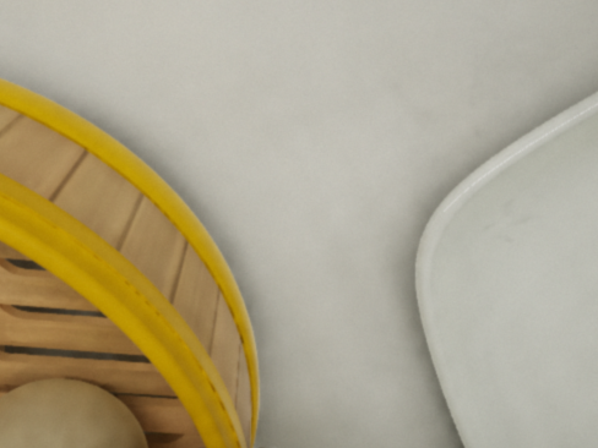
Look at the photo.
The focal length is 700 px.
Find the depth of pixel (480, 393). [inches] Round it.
9 inches
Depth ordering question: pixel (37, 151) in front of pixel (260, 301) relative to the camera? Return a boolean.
true
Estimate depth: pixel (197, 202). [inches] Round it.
9 inches
